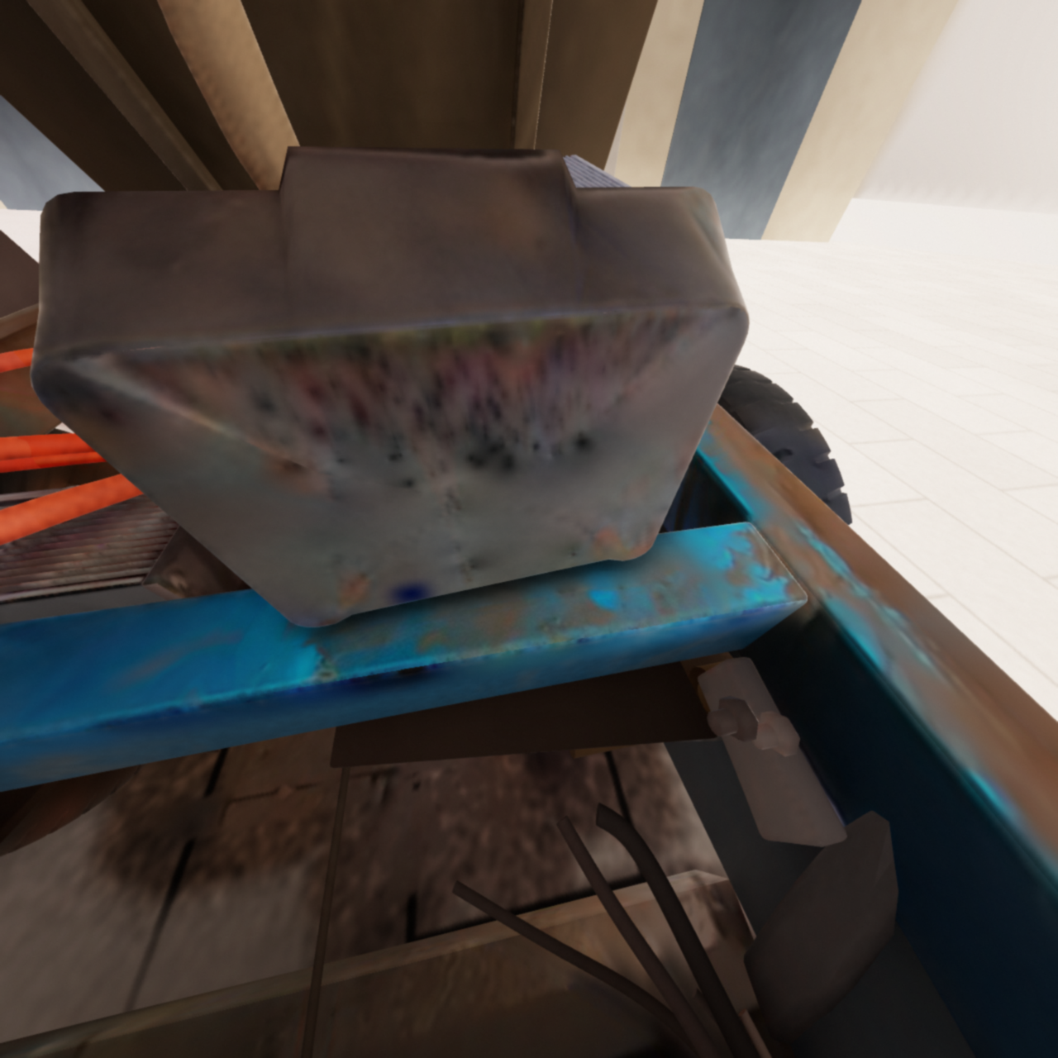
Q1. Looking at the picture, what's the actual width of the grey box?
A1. About 135 millimetres

